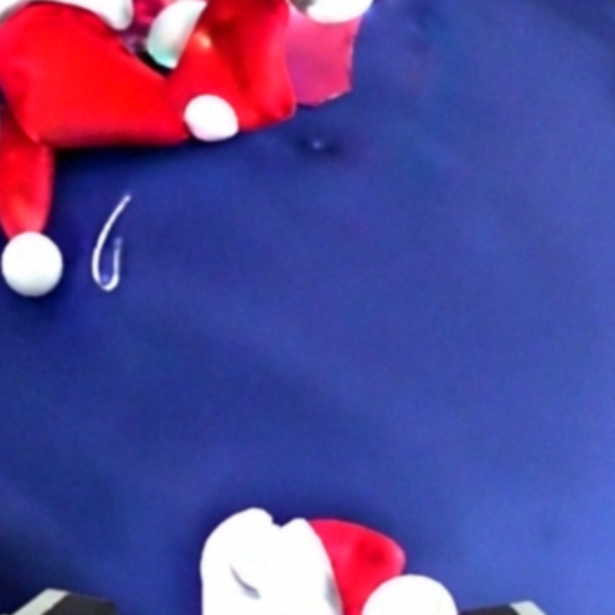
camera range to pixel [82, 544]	0.096 metres
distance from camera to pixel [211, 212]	0.112 metres
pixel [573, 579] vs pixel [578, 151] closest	Pixel [573, 579]
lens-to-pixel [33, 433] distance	0.101 metres
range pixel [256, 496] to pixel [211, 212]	0.069 metres
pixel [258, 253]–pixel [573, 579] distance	0.121 metres
